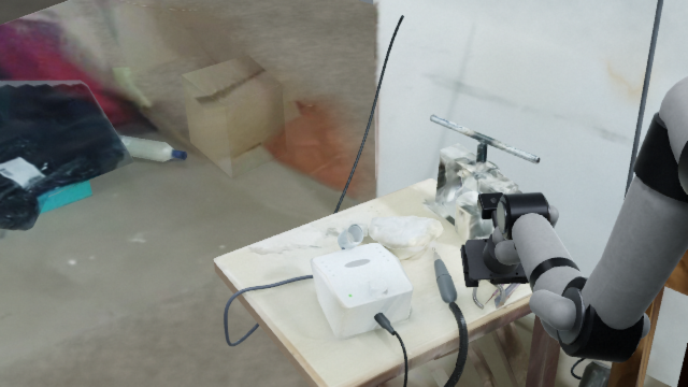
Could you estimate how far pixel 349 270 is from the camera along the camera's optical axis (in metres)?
1.45

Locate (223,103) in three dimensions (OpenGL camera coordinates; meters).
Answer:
(-0.378, 0.280, -2.885)

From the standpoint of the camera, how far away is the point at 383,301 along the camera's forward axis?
1.42m

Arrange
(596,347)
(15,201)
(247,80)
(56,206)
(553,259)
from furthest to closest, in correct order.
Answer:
(247,80) > (56,206) > (15,201) > (553,259) > (596,347)

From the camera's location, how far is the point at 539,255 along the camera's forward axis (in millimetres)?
1148

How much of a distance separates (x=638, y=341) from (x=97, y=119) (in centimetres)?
237.4

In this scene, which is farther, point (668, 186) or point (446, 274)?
point (446, 274)

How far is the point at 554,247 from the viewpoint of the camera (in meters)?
1.15

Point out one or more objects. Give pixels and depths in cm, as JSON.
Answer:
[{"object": "grey handpiece holder", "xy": [350, 241], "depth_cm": 146.7}, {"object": "plastic bottle", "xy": [143, 146], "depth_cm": 307.3}, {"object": "carton", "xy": [243, 127], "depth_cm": 294.7}]

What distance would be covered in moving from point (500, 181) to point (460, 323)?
0.27m

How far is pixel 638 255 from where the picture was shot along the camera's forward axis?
0.91m

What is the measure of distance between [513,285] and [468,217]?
0.502 ft

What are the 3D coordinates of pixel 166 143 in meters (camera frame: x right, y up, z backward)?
(-0.593, 0.167, -3.082)

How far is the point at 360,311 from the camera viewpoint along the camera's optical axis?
4.639 feet

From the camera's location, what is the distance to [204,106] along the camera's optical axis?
2.99 meters

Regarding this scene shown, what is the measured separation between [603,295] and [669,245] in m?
0.09

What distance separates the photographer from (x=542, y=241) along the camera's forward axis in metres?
1.17
